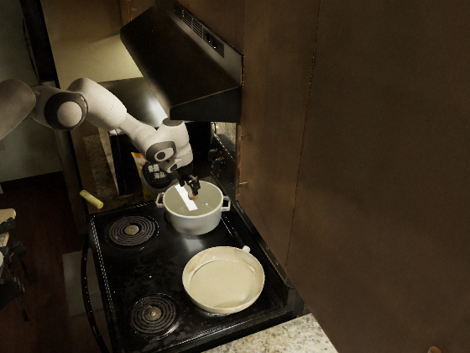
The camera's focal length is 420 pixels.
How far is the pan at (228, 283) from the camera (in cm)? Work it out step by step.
Physical size ≈ 29.0 cm
Edges: (182, 280), (264, 280)
Apparent size = 264 - 182 = 82 px
Distance = focal length × physical size / apparent size = 420 × 29.0 / 82 = 148.5 cm
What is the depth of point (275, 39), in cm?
72.8
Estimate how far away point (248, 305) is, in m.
1.406
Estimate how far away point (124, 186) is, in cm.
199.6
